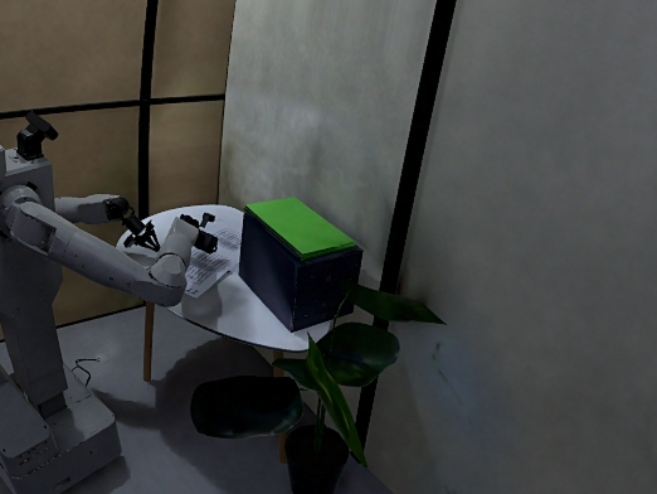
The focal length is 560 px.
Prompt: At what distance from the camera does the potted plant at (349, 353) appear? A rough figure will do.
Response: 1.8 metres, roughly.

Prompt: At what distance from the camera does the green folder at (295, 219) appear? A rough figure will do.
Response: 1.9 metres, roughly.

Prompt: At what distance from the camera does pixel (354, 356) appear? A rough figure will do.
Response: 1.8 metres, roughly.

